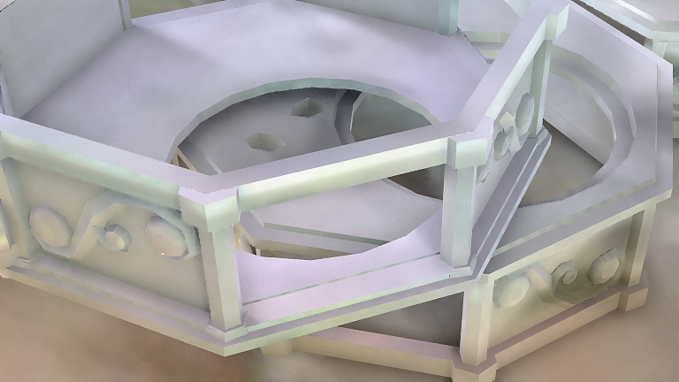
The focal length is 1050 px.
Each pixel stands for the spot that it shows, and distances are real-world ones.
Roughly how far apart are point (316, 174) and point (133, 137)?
0.072m

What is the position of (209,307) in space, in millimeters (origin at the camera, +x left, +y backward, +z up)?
(23, -183, -20)

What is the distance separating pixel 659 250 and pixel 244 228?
108mm

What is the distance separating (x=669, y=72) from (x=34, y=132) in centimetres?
15.4

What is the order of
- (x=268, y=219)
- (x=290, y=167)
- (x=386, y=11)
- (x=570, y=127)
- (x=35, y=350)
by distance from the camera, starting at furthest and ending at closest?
1. (x=570, y=127)
2. (x=386, y=11)
3. (x=35, y=350)
4. (x=268, y=219)
5. (x=290, y=167)

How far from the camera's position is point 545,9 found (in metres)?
0.205

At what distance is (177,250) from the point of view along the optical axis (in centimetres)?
17.8

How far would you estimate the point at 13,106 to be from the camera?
0.231 meters

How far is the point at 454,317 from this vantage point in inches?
9.56

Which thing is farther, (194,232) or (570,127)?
(570,127)

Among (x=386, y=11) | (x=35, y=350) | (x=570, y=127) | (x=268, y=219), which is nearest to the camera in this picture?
(x=268, y=219)

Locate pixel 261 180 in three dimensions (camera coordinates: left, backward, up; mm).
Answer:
(12, -167, 2)

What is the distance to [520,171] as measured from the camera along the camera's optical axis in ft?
0.709

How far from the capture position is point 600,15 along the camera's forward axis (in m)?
0.345

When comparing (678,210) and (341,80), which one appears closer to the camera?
(341,80)

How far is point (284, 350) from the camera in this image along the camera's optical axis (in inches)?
9.18

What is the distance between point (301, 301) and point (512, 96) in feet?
0.190

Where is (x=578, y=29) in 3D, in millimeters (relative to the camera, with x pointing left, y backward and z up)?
(-61, -268, 41)

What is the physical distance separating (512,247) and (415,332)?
0.136ft

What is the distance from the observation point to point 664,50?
0.909 feet

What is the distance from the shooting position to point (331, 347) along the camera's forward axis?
232 millimetres

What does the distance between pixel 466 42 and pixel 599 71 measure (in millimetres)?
33

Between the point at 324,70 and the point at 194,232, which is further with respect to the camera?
the point at 324,70
